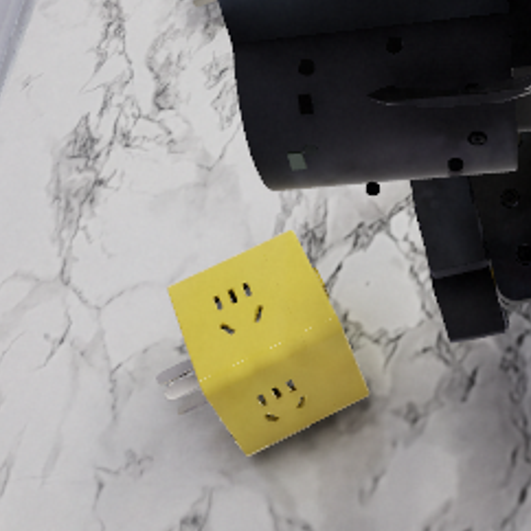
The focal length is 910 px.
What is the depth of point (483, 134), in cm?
19.3
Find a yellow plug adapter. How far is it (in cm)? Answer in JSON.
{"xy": [266, 365], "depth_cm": 34.8}
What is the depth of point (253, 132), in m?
0.195
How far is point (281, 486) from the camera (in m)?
0.376
